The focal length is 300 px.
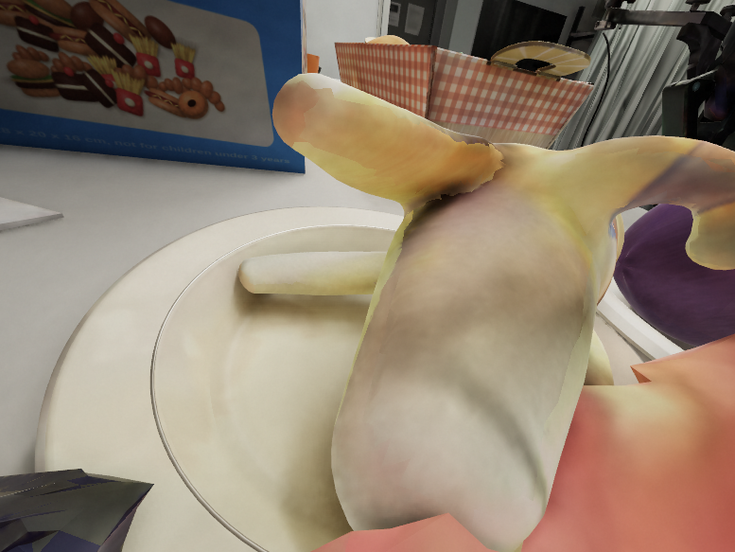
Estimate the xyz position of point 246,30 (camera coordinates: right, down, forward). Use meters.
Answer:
(-0.073, -0.151, 0.210)

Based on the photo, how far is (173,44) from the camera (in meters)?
0.210

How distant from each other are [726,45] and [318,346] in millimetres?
405

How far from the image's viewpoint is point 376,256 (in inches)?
4.50

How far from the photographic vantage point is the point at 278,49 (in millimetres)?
216

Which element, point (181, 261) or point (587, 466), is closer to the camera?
point (587, 466)

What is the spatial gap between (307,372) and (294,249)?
5.7 centimetres

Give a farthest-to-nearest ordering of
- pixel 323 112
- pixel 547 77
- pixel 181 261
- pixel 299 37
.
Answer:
pixel 547 77 → pixel 299 37 → pixel 181 261 → pixel 323 112

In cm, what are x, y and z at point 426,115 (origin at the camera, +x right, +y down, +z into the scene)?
(5.0, -12.9, 25.4)

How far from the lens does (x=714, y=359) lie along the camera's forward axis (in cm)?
6.0

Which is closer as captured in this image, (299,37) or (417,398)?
(417,398)

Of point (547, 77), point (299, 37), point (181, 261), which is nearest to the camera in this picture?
point (181, 261)

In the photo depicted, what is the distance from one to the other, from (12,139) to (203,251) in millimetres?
227

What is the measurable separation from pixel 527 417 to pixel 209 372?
78mm

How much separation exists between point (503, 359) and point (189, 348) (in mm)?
77

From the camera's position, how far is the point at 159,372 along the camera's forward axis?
68 mm

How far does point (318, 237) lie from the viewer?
0.136 meters

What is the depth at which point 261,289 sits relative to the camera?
0.103m

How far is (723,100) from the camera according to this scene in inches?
9.53

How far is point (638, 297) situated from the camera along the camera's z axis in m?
0.117

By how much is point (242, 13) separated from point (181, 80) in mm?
57

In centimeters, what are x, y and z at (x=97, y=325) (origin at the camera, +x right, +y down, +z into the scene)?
(-5.9, 1.2, 7.2)

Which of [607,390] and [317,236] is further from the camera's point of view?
[317,236]
